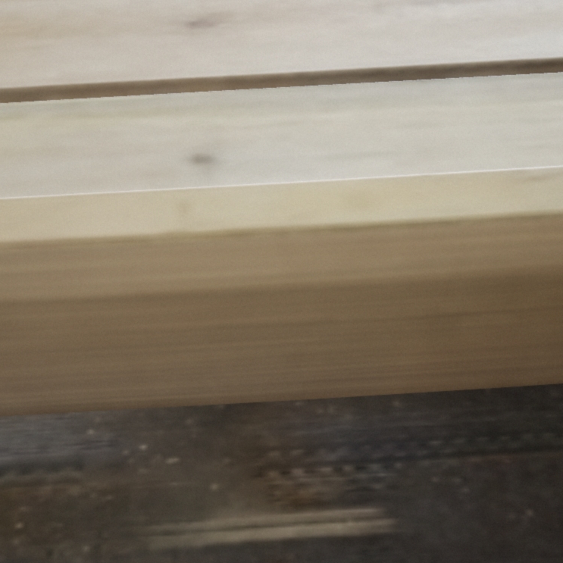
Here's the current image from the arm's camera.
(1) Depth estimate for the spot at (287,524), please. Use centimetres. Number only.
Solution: 51.6
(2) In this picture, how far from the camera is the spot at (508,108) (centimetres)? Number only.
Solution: 22.3
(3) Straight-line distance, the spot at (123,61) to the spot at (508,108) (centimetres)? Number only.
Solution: 14.4
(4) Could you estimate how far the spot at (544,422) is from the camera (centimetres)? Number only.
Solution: 55.3
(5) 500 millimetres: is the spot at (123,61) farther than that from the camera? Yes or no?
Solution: No.
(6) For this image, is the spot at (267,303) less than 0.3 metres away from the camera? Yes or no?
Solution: Yes.
